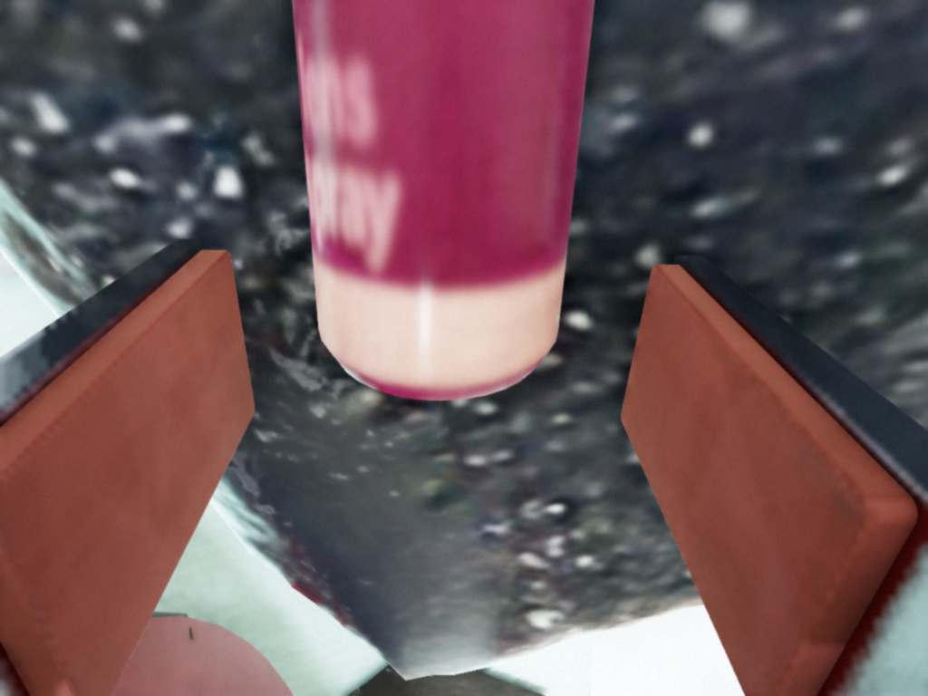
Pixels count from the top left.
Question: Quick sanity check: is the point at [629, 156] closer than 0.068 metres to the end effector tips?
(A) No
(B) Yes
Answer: (B)

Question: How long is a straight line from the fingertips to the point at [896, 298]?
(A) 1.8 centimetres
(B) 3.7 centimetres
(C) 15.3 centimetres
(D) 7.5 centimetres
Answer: (D)

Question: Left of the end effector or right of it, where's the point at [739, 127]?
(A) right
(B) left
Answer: (A)

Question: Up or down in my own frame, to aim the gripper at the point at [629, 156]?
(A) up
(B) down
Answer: (A)

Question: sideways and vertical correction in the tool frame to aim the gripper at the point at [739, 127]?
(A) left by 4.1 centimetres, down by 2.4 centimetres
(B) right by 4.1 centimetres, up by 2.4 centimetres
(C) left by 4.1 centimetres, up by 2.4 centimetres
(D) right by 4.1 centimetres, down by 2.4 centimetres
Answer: (B)

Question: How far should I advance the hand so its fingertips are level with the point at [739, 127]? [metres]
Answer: 0.018 metres

